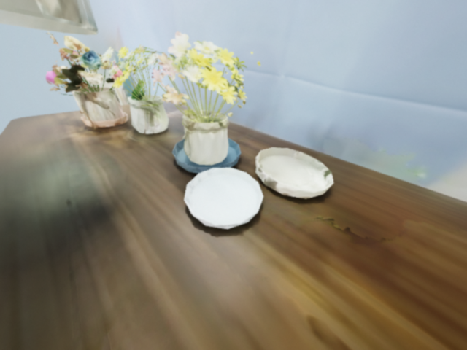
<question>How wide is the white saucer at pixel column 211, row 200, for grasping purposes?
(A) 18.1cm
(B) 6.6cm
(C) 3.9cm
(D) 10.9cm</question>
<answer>D</answer>
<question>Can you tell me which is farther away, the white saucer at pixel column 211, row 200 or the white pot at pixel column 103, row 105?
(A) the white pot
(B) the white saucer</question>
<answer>A</answer>
